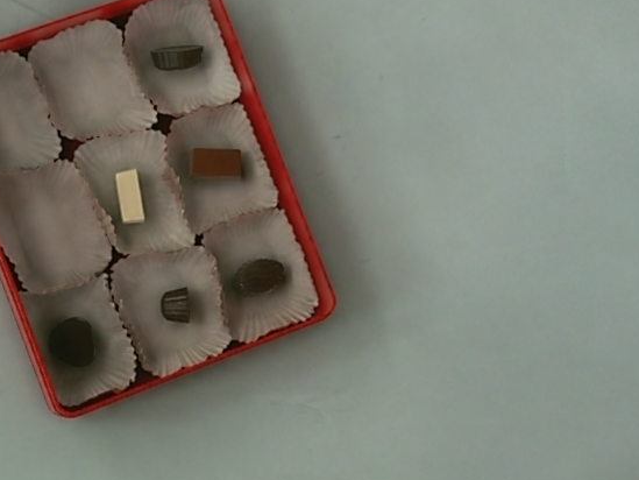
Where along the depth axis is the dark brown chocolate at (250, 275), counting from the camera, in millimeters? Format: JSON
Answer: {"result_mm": 1149}
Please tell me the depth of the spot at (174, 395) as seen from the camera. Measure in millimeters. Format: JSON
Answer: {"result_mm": 1152}
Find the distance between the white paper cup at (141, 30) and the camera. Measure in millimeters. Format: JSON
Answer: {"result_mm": 1162}
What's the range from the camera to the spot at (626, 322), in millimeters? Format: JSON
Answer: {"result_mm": 1229}
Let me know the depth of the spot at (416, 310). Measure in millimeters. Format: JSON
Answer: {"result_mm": 1195}
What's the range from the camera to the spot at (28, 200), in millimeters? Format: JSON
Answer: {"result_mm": 1139}
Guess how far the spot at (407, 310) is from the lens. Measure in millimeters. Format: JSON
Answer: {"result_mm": 1194}
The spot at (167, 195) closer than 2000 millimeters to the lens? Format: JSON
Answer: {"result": true}
